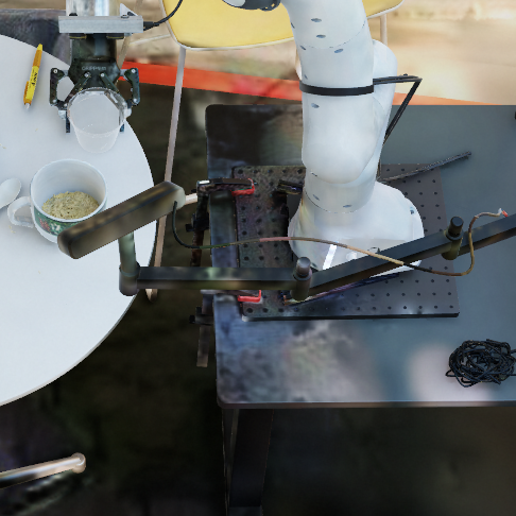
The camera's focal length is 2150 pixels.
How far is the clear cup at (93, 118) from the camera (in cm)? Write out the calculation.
Physical span ≈ 9.8 cm
Edge pixels: (80, 144), (108, 89)
Span in the image = sqrt((108 - 80)^2 + (144 - 89)^2) = 62 px
Distance from the camera = focal length * physical span / span in the image = 2150 * 9.8 / 62 = 339.8 cm
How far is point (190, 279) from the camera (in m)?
2.820
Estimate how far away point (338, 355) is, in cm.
346.3
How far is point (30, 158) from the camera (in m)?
3.444
